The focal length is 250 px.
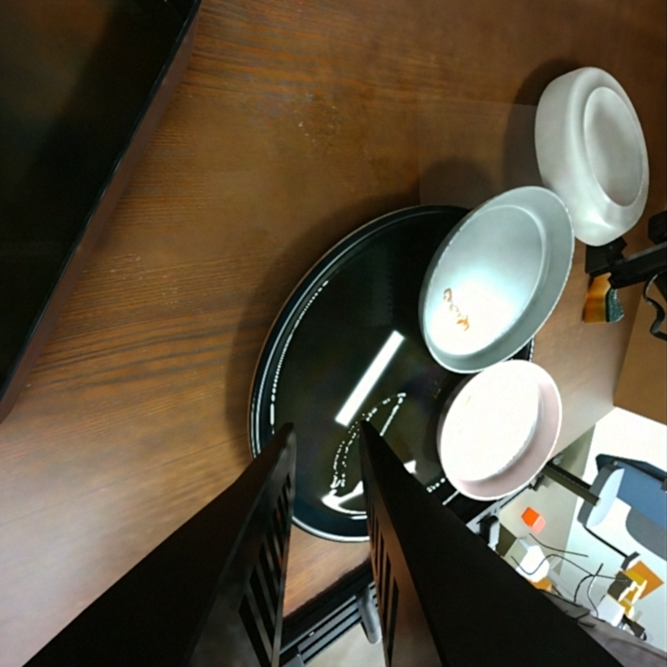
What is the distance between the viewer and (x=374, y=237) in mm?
199

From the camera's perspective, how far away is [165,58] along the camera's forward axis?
0.133m

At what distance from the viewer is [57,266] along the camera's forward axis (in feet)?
0.440

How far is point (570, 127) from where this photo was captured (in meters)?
0.231

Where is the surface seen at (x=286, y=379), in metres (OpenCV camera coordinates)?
(-0.039, 0.037, 0.206)

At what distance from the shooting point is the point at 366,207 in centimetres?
20.9

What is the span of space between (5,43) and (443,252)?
26.1cm

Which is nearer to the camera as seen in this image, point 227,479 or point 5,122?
point 5,122

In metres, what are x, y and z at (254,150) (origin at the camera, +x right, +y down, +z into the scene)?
(-0.052, -0.120, 0.166)

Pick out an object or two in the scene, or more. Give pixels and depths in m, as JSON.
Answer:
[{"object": "light blue white plate", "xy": [466, 287], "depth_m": 0.259}, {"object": "pinkish white plate", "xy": [498, 458], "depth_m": 0.347}]

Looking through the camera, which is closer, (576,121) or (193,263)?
(193,263)

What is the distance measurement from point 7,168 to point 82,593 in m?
0.280

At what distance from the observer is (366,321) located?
22.7cm

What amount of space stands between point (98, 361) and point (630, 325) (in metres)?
0.845

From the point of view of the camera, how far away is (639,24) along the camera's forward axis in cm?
30.4

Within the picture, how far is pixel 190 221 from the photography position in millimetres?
160

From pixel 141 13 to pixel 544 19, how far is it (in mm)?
350

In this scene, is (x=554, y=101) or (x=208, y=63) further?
(x=554, y=101)
